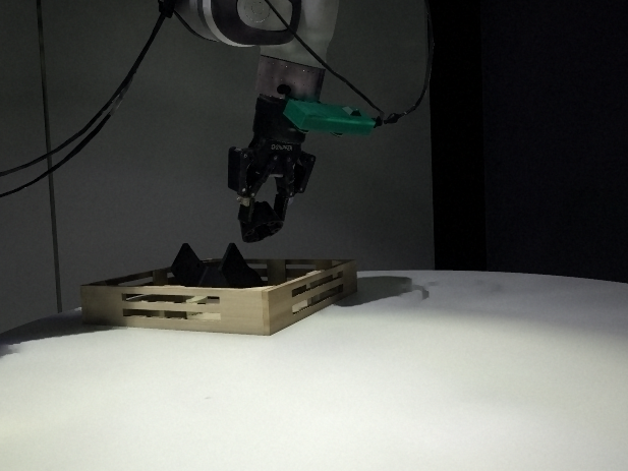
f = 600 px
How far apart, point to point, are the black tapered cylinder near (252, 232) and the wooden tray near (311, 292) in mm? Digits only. 127
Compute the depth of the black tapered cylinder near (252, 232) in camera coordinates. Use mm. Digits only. 843
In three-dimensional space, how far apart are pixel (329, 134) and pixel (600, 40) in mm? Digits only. 644
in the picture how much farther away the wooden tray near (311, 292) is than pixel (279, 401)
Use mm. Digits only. 325
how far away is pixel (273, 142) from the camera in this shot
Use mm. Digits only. 807
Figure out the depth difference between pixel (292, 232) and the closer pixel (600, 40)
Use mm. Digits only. 203
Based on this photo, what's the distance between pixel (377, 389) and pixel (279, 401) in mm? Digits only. 80
